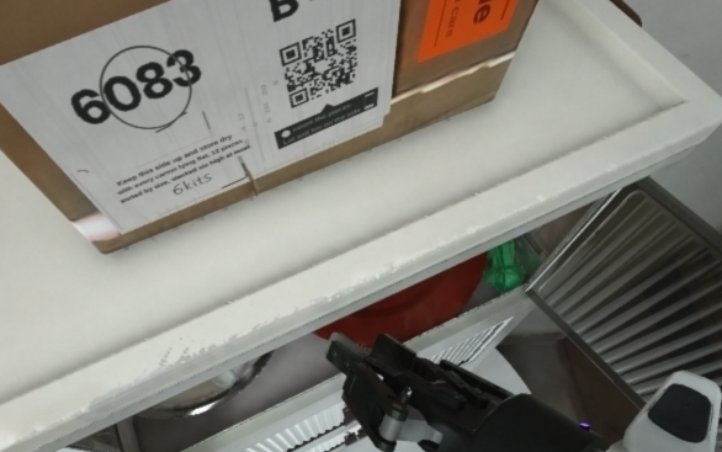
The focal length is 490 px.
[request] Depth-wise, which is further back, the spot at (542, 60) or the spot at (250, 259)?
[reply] The spot at (542, 60)
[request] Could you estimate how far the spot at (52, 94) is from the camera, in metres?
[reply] Approx. 0.164 m
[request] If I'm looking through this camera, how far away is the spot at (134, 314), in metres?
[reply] Approx. 0.240 m
